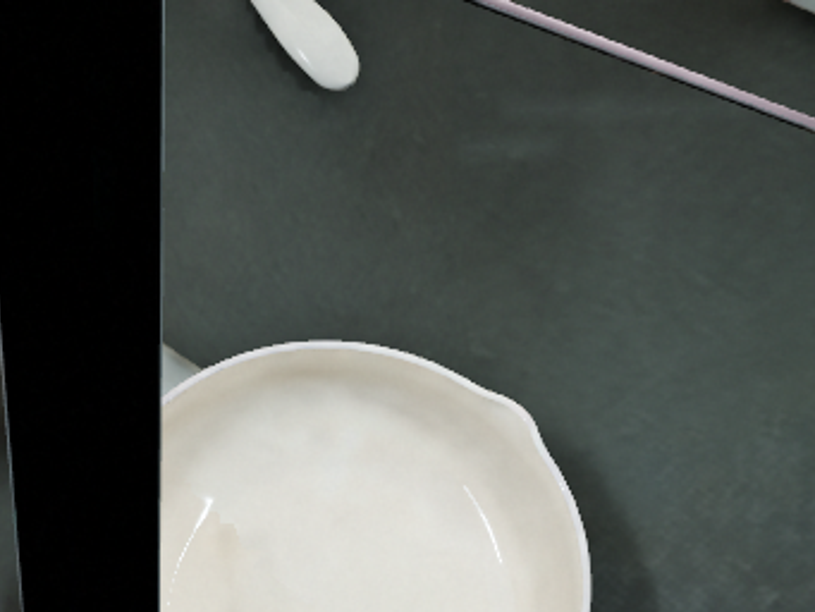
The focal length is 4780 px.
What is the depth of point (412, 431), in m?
1.107
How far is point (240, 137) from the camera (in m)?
1.138
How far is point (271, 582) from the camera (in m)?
1.097
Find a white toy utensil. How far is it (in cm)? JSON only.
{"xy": [292, 25], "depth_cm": 114.2}
